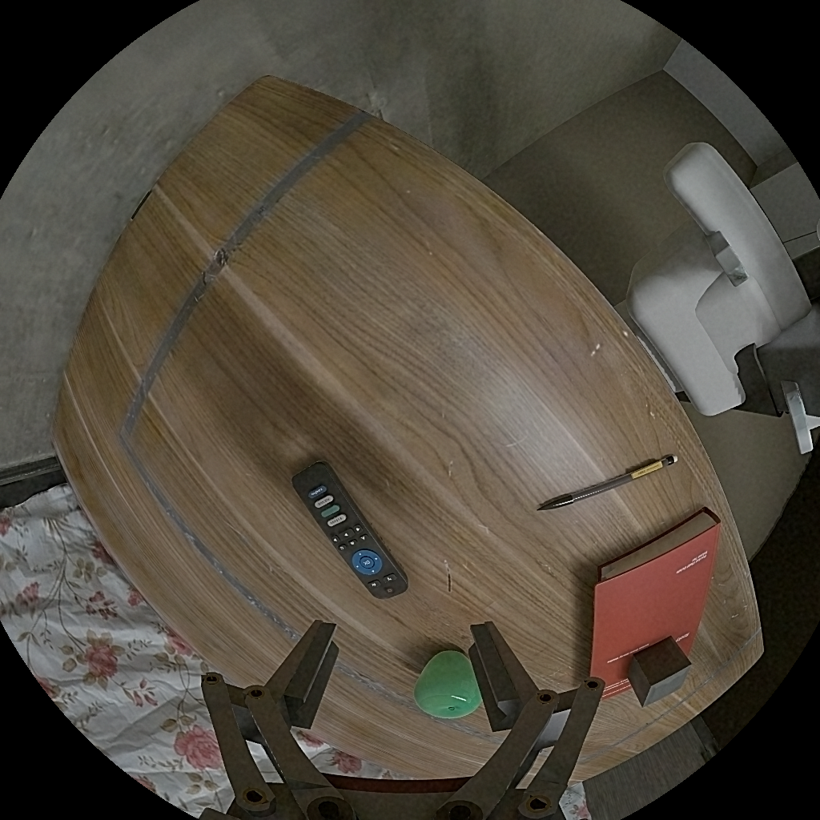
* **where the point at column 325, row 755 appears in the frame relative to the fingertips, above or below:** below
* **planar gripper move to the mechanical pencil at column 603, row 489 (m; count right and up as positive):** 0.171, 0.063
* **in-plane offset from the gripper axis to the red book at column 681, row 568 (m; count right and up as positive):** 0.270, -0.027
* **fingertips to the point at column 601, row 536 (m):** 0.212
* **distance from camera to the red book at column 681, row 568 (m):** 0.203
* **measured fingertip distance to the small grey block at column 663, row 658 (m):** 0.319
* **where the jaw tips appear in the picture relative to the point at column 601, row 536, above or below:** below
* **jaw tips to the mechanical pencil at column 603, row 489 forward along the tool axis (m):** 0.083
